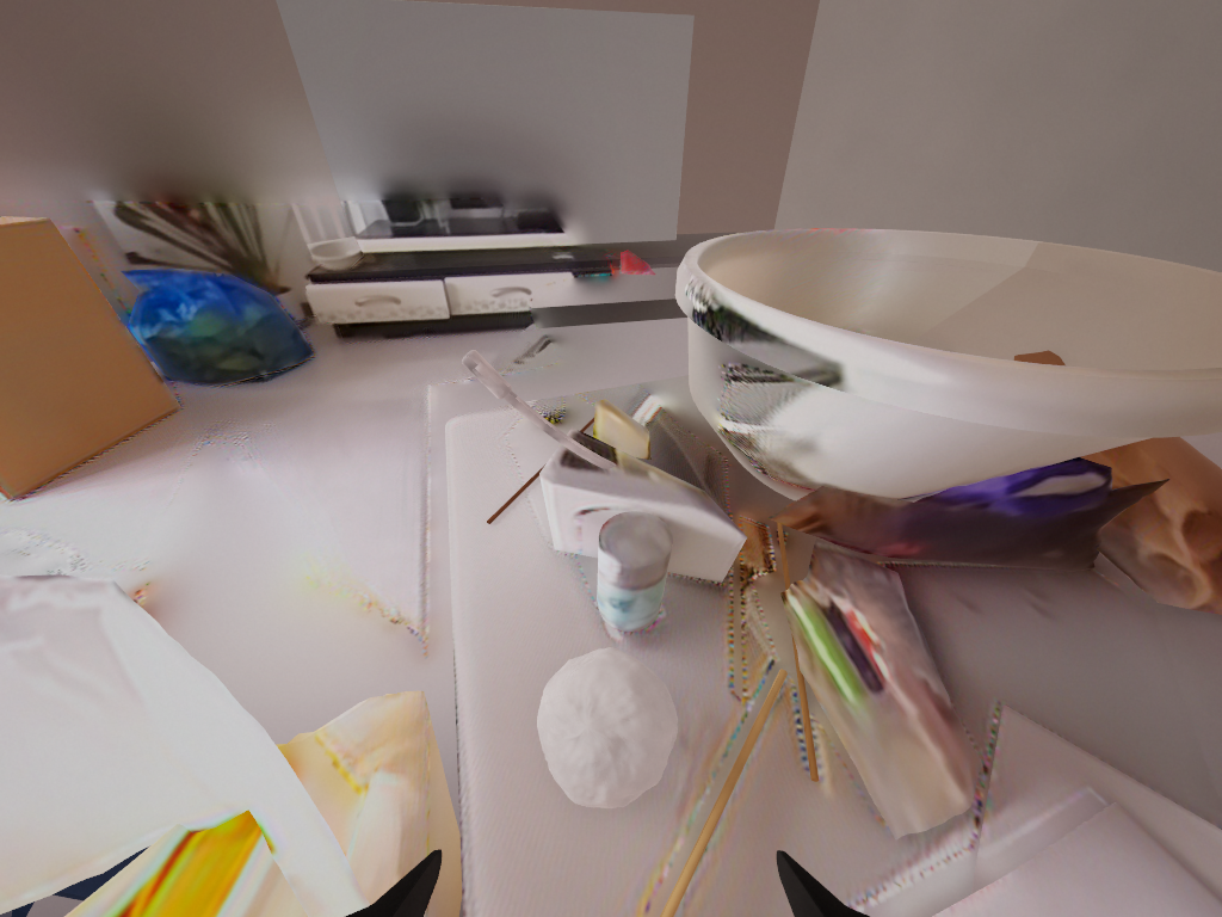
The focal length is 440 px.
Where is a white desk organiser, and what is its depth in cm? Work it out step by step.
Position in the image: (575, 506)
Edge pixels: (552, 536), (608, 444)
Apparent span = √((608 − 552)² + (536 − 444)²) = 108 px
Physical span ≈ 8.5 cm
Distance = focal length × physical span ÷ apparent span = 440 × 8.5 ÷ 108 = 34.6 cm
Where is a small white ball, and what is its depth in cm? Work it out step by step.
Position in the image: (618, 758)
Edge pixels: (544, 752), (674, 704)
Apparent span = √((674 − 544)² + (752 − 704)²) = 139 px
Physical span ≈ 6.4 cm
Distance = focal length × physical span ÷ apparent span = 440 × 6.4 ÷ 139 = 20.3 cm
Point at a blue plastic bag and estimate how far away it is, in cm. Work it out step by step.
Position in the image: (246, 337)
Edge pixels: (217, 273), (217, 385)
Apparent span = 385 − 273 = 112 px
Physical span ≈ 37.3 cm
Distance = focal length × physical span ÷ apparent span = 440 × 37.3 ÷ 112 = 146.5 cm
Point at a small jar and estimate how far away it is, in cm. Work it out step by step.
Position in the image: (640, 601)
Edge pixels: (628, 631), (638, 511)
Apparent span = √((638 − 628)² + (631 − 511)²) = 120 px
Physical span ≈ 8.2 cm
Distance = focal length × physical span ÷ apparent span = 440 × 8.2 ÷ 120 = 30.1 cm
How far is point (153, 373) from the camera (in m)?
1.342
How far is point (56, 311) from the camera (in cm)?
111.8
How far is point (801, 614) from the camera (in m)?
0.287
